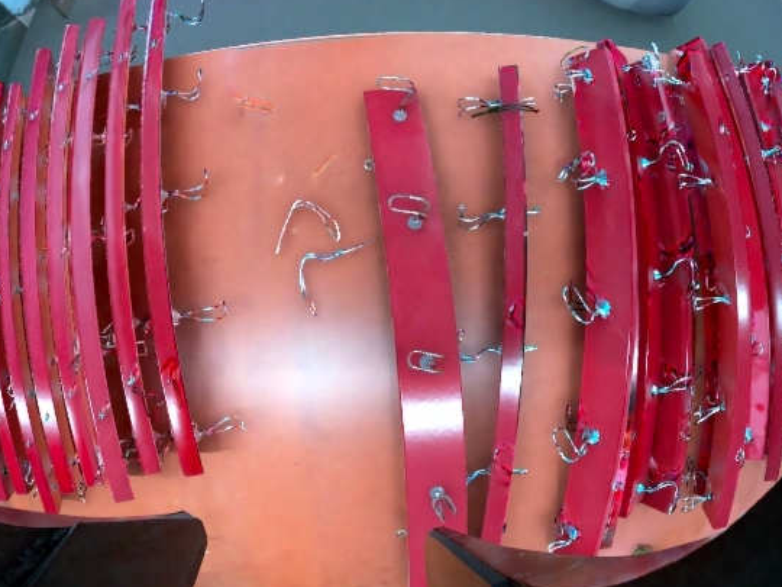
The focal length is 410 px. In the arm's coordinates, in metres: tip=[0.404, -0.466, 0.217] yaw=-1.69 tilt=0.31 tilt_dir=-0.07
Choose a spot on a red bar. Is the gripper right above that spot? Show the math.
Red bar: at (427, 318)
Spot straight below the gripper: (347, 376)
Error right in the image ~ 0.054 m
Error up in the image ~ 0.045 m
Image right, in the arm's axes = (cos(yaw), sin(yaw)) = (cos(-1.69), sin(-1.69)) = (-0.119, -0.993)
Image up, in the arm's axes = (-sin(yaw), cos(yaw)) = (0.993, -0.119)
Move = error right * image right + error up * image up = 0.054 * (-0.119, -0.993) + 0.045 * (0.993, -0.119) = (0.038, -0.059) m
Goal = tip + move = (0.404, -0.466) + (0.038, -0.059) = (0.442, -0.525) m
Distance to move = sqrt(0.038**2 + (-0.059)**2) = 0.070 m
Lined up (within 0.02 m)? 0.070 >= 0.02, so no
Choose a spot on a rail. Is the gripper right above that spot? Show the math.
Rail: at (103, 442)
Spot straight below the gripper: (347, 376)
Error right in the image ~ -0.174 m
Error up in the image ~ -0.054 m
Image right, in the arm's axes = (cos(yaw), sin(yaw)) = (cos(-1.69), sin(-1.69)) = (-0.119, -0.993)
Image up, in the arm's axes = (-sin(yaw), cos(yaw)) = (0.993, -0.119)
Move = error right * image right + error up * image up = -0.174 * (-0.119, -0.993) + (-0.054) * (0.993, -0.119) = (-0.033, 0.179) m
Goal = tip + move = (0.404, -0.466) + (-0.033, 0.179) = (0.371, -0.287) m
Distance to move = sqrt((-0.033)**2 + 0.179**2) = 0.182 m
Lined up (within 0.02 m)? 0.182 >= 0.02, so no
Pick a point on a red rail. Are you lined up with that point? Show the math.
Red rail: at (619, 355)
Spot straight below the gripper: (347, 376)
Error right in the image ~ 0.187 m
Error up in the image ~ 0.012 m
Image right, in the arm's axes = (cos(yaw), sin(yaw)) = (cos(-1.69), sin(-1.69)) = (-0.119, -0.993)
Image up, in the arm's axes = (-sin(yaw), cos(yaw)) = (0.993, -0.119)
Move = error right * image right + error up * image up = 0.187 * (-0.119, -0.993) + 0.012 * (0.993, -0.119) = (-0.010, -0.187) m
Goal = tip + move = (0.404, -0.466) + (-0.010, -0.187) = (0.394, -0.653) m
Distance to move = sqrt((-0.010)**2 + (-0.187)**2) = 0.187 m
Lined up (within 0.02 m)? 0.187 >= 0.02, so no
